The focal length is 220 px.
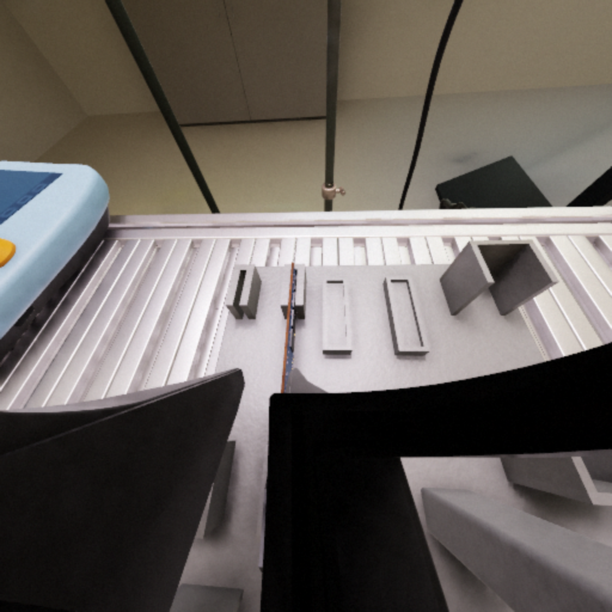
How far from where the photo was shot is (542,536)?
0.060 metres

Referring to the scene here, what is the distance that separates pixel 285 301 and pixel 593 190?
5.945ft

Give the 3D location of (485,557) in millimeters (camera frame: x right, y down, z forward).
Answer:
(54, 76, 66)

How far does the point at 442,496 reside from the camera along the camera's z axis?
0.095m

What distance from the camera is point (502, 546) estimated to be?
0.198 ft

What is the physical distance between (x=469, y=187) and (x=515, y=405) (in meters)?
1.943

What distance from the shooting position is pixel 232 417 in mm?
93

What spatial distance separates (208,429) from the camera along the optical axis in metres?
0.072

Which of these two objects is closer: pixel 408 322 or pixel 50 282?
pixel 408 322

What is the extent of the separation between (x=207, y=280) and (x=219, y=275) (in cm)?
1.1

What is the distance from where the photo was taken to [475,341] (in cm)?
14.6

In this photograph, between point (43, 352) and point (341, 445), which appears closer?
point (341, 445)

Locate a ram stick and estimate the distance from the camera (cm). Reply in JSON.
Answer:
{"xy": [287, 346], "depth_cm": 12.2}

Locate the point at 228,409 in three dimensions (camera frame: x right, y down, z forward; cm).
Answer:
(-3.1, 4.2, 8.9)

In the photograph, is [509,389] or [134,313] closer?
[509,389]

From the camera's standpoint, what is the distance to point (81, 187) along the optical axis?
0.653 ft

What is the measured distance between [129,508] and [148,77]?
72.0 centimetres

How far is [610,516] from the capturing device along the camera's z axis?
4.02 inches
